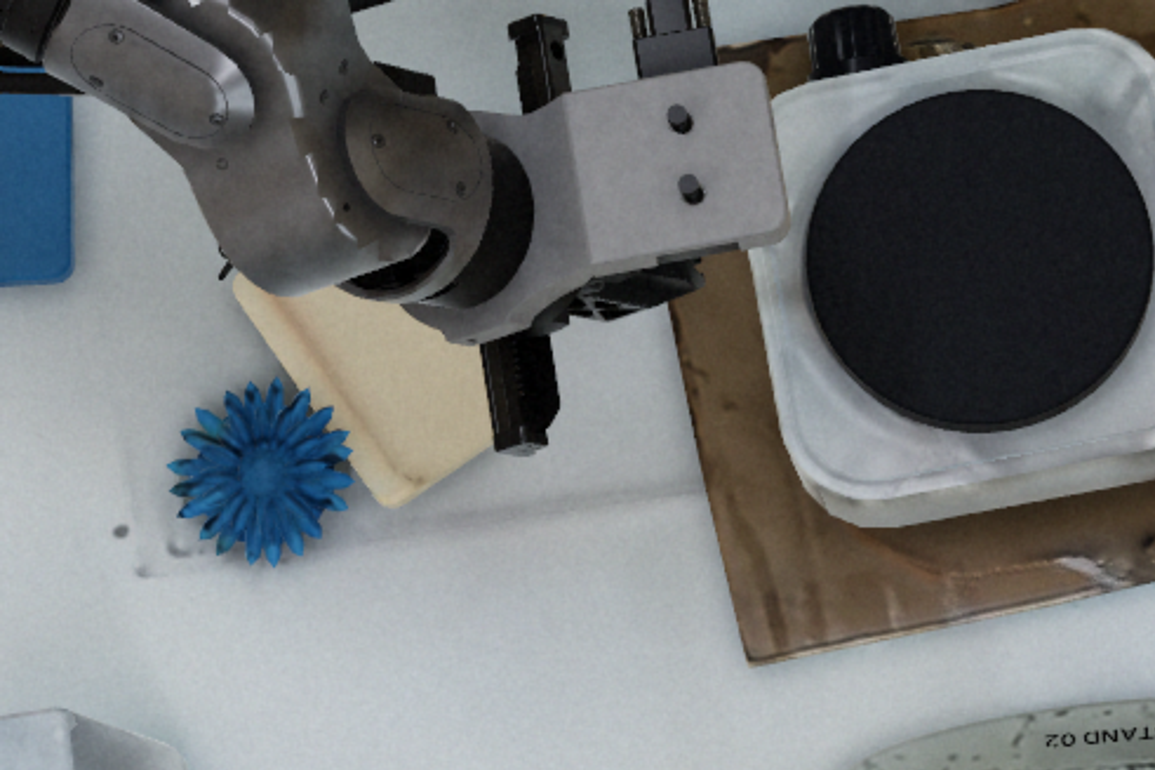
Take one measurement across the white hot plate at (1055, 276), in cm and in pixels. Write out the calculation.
Physical span ≈ 13.9 cm
Edges: (940, 57), (1023, 503)
Span in pixels = √((1023 − 940)² + (503 − 57)²) = 454 px
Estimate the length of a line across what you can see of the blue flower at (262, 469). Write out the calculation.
Physical span ≈ 5.1 cm
Edges: (195, 413), (319, 518)
Span in pixels = √((319 − 195)² + (518 − 413)²) = 162 px
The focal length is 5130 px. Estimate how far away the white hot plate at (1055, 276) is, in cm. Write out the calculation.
Depth = focal length × physical span / span in pixels = 5130 × 13.9 / 454 = 157.1 cm
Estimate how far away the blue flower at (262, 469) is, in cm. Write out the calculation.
Depth = focal length × physical span / span in pixels = 5130 × 5.1 / 162 = 161.5 cm
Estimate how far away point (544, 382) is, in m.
1.446
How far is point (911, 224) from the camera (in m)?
1.541
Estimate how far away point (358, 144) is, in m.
1.340
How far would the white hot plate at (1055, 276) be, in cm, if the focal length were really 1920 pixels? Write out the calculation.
Depth = focal length × physical span / span in pixels = 1920 × 13.9 / 454 = 58.8 cm
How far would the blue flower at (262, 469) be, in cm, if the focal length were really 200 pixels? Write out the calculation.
Depth = focal length × physical span / span in pixels = 200 × 5.1 / 162 = 6.3 cm
